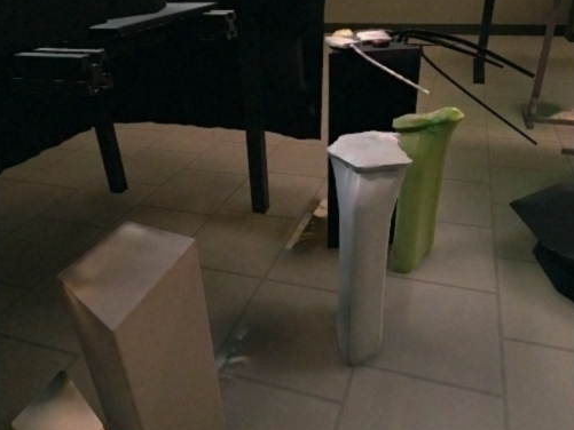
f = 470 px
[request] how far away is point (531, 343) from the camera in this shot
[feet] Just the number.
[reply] 4
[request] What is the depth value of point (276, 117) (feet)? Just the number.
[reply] 5
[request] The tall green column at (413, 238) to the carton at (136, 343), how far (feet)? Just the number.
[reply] 3
